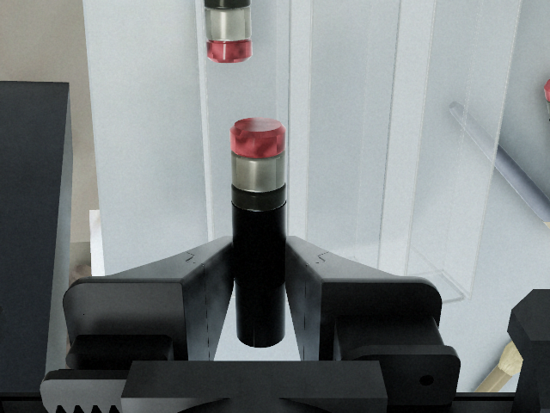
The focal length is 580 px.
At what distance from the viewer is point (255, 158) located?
178 mm

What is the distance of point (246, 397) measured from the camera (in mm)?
105

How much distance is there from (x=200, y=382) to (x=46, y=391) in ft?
0.133

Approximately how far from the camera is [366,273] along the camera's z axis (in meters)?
0.144

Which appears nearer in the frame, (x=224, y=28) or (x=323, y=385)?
(x=323, y=385)

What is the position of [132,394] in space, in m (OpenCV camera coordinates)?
(-0.026, 0.034, 0.105)

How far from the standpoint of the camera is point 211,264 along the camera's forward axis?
166 millimetres

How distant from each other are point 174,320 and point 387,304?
0.168 feet

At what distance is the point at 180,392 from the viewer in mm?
106

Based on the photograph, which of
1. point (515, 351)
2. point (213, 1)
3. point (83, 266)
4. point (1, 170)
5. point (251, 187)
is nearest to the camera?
point (251, 187)

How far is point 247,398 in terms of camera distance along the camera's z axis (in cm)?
10.4

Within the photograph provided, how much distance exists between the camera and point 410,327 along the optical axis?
135 millimetres

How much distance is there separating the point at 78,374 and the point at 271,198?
0.081 meters

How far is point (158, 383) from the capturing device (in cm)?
10.8

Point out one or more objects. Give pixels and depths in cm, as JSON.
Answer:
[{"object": "black lipstick", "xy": [266, 269], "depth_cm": 19.6}]

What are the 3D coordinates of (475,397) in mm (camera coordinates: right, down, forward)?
(48, 45, 138)

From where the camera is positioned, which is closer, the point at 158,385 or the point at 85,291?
the point at 158,385

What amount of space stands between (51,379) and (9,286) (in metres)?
0.331
